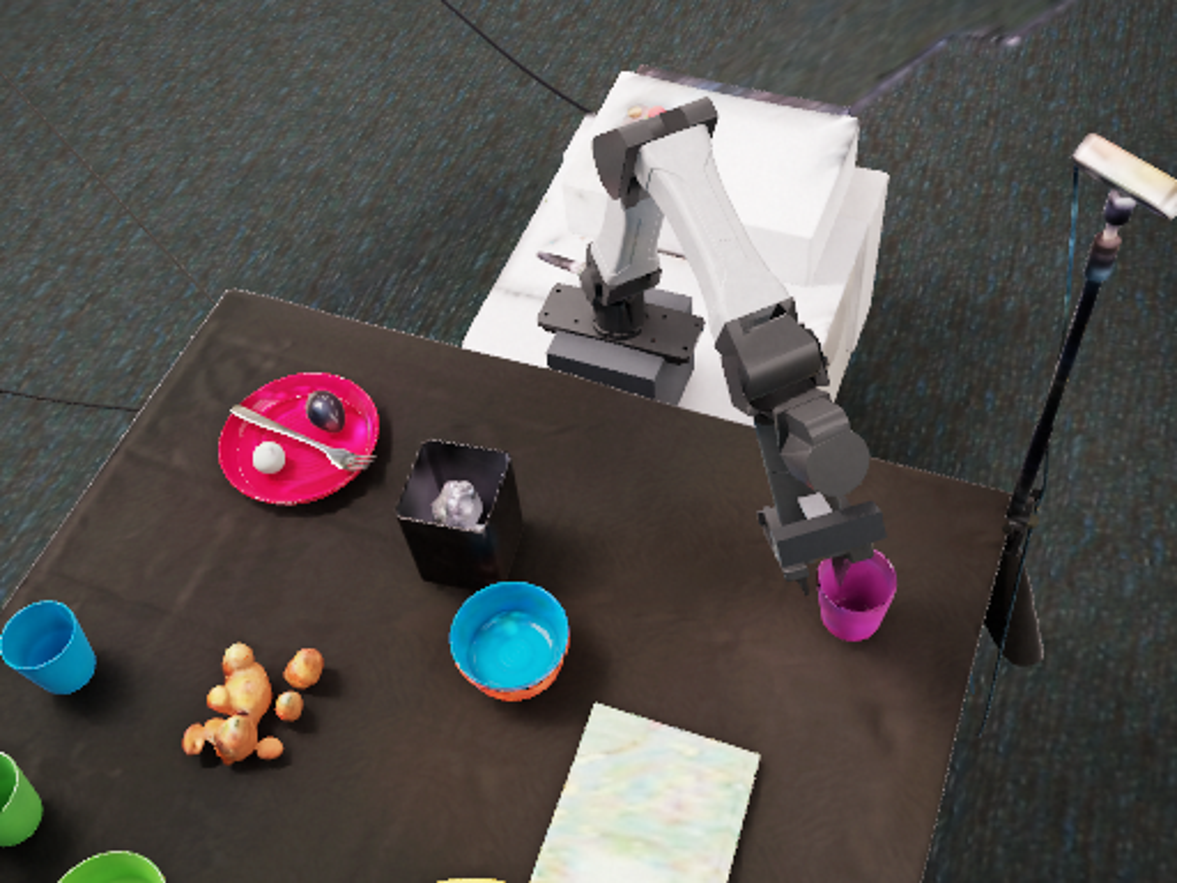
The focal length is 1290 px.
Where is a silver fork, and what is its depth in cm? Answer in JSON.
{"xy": [339, 456], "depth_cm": 147.0}
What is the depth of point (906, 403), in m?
2.17
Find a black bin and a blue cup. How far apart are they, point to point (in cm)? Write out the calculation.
Black bin: at (447, 543), depth ~ 129.6 cm
Blue cup: at (44, 647), depth ~ 134.6 cm
Gap in the image plane ~ 43.9 cm
Depth gap = 134.6 - 129.6 = 5.0 cm
Distance = sqrt(gap in the image plane**2 + depth gap**2) = sqrt(43.9**2 + 5.0**2) = 44.2 cm
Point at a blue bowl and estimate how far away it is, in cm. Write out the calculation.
Position in the image: (504, 651)
Edge pixels: (450, 636), (567, 636)
Span in pixels = 567 - 450 = 117 px
True span ~ 11.7 cm
Distance from the camera = focal length * true span / span in pixels = 1290 * 11.7 / 117 = 129.0 cm
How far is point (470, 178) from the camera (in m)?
2.58
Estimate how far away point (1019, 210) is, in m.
2.41
